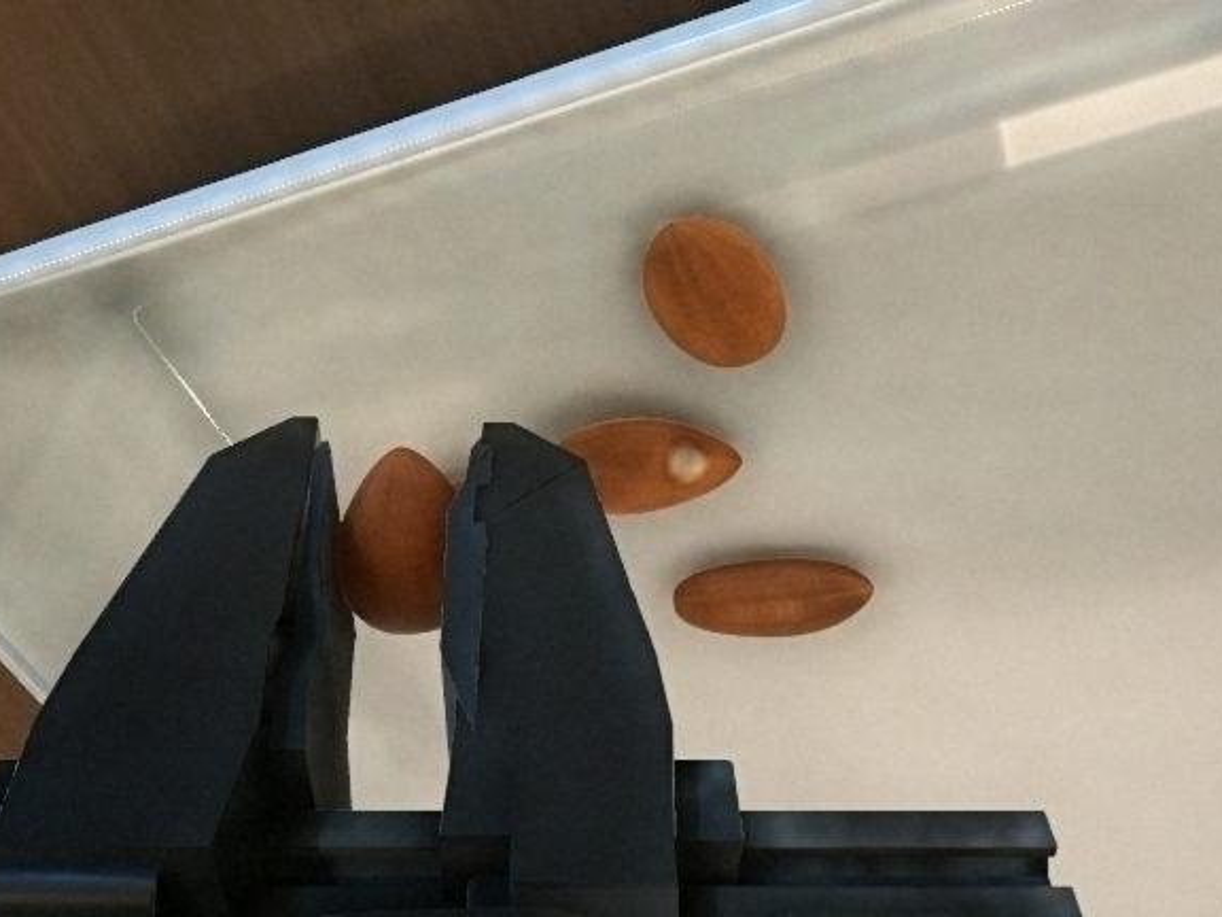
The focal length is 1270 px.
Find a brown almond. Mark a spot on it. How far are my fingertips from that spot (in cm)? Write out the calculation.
Where the fingertips would meet: at (408, 531), depth ≈ 12.1 cm
Brown almond: at (732, 310), depth ≈ 12.7 cm
Forward = object depth - fingertip depth = 12.7 - 12.1 = 0.6 cm
Right of the fingertips ≈ 3.2 cm
Down from the fingertips ≈ -2.2 cm
Total distance = √(forward² + right² + down²) = √(0.6² + 3.2² + (-2.2)²) = 3.9 cm
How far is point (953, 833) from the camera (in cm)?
9.1
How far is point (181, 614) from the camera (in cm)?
9.5
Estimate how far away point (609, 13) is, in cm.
11.8
